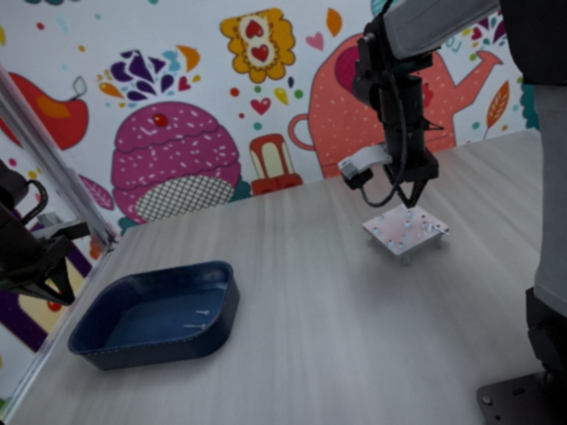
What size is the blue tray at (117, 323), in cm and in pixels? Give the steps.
Physical span ≈ 26.1 cm
Edges: (72, 332), (238, 304)
Span in the image = √((238 − 72)² + (332 − 304)²) = 168 px
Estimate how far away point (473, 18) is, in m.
0.301
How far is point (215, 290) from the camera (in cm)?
65.5
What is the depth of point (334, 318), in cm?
55.2
